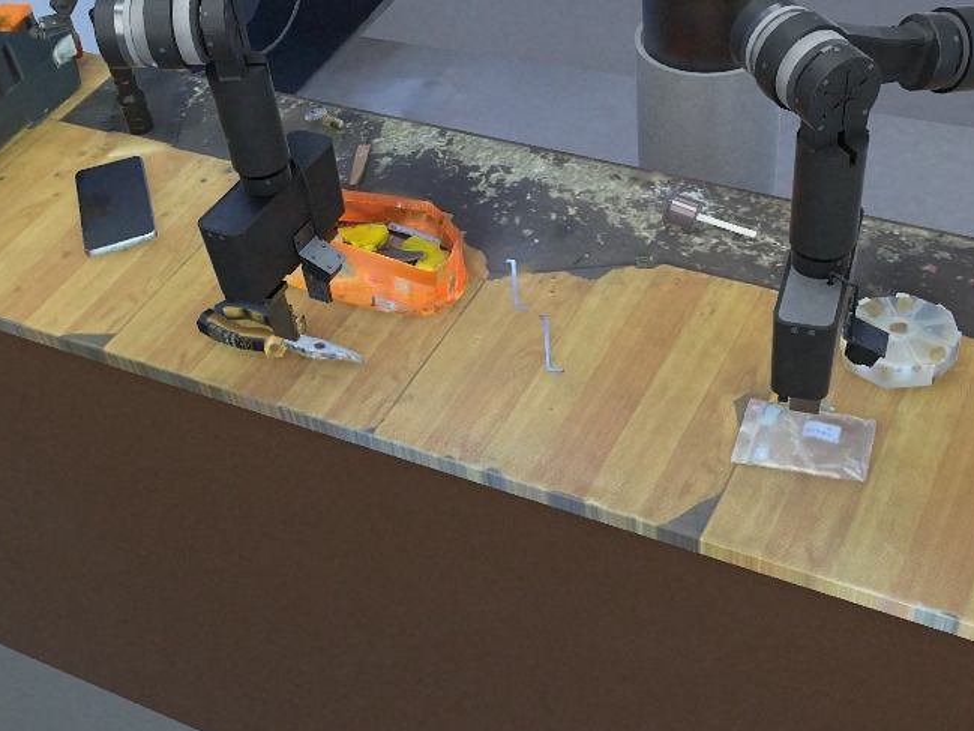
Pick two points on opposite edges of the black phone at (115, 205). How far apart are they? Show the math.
Physical size ~ 7.8 cm
Edges: (79, 213), (151, 199)
Apparent size = sqrt((151 - 79)**2 + (213 - 199)**2) = 73 px
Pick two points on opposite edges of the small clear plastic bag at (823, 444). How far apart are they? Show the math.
Physical size ~ 10.8 cm
Edges: (740, 430), (870, 452)
Apparent size = sqrt((870 - 740)**2 + (452 - 430)**2) = 132 px
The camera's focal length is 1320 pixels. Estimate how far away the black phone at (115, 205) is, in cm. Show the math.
Depth = focal length * physical size / apparent size = 1320 * 7.8 / 73 = 141.0 cm
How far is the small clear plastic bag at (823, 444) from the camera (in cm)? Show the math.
Depth = focal length * physical size / apparent size = 1320 * 10.8 / 132 = 108.0 cm
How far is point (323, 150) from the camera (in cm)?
112.1
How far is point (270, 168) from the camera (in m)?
1.06
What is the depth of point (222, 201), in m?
1.08
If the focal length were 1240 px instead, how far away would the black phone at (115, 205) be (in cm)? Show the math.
Depth = focal length * physical size / apparent size = 1240 * 7.8 / 73 = 132.5 cm
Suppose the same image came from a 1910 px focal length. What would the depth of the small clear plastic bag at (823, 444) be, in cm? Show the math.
Depth = focal length * physical size / apparent size = 1910 * 10.8 / 132 = 156.3 cm
